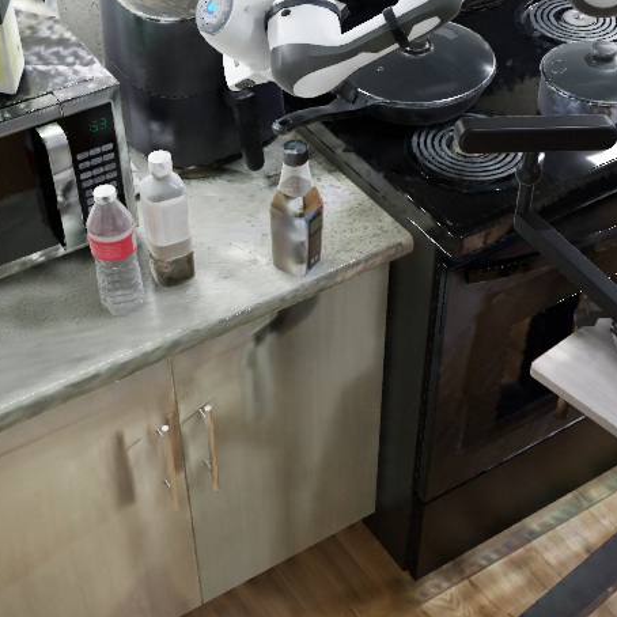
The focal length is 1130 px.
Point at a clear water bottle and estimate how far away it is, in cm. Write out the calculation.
Location: (116, 246)
Edge pixels: (95, 262), (135, 254)
Size in the image = sqrt((135 - 95)^2 + (262 - 254)^2) = 41 px
Physical size: about 5.7 cm
Depth = focal length * physical size / size in the image = 1130 * 5.7 / 41 = 157.1 cm
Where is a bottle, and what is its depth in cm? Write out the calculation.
Location: (169, 205)
Edge pixels: (145, 233), (191, 226)
Size in the image = sqrt((191 - 145)^2 + (233 - 226)^2) = 47 px
Physical size: about 6.6 cm
Depth = focal length * physical size / size in the image = 1130 * 6.6 / 47 = 158.7 cm
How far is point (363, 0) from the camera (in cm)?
205.4
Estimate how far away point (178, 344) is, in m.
1.612
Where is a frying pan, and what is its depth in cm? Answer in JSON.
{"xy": [291, 124], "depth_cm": 171.9}
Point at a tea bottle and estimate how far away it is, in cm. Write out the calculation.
Location: (295, 227)
Edge pixels: (269, 219), (323, 219)
Size in the image = 323 - 269 = 54 px
Physical size: about 7.9 cm
Depth = focal length * physical size / size in the image = 1130 * 7.9 / 54 = 165.3 cm
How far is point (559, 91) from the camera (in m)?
1.806
